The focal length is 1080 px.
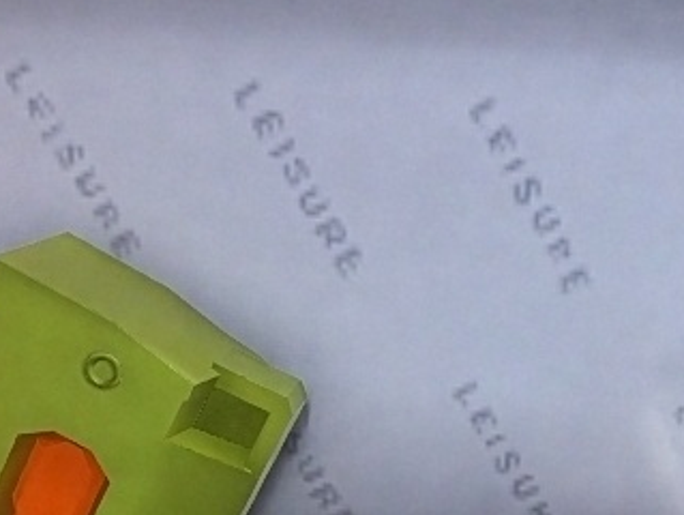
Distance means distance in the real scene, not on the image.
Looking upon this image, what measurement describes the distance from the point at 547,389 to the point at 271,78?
49 millimetres

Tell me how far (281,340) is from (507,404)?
0.094 ft

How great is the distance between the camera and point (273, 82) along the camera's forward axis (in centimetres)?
13.0

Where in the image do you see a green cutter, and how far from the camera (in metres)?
(136,475), 0.123 metres

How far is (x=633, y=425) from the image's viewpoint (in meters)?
0.127

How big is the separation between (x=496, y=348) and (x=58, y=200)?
0.181ft

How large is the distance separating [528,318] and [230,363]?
1.38 inches

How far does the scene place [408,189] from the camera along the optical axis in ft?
0.420

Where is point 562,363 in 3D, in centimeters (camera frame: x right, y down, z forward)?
(2.7, 1.3, 12.8)

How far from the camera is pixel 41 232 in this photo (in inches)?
5.47

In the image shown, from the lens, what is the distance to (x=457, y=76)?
4.91 inches

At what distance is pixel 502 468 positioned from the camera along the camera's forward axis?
0.432ft

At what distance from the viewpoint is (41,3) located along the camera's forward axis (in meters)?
0.134

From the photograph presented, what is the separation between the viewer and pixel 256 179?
0.132 m

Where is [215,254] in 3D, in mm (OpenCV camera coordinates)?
(-15, 0, 134)
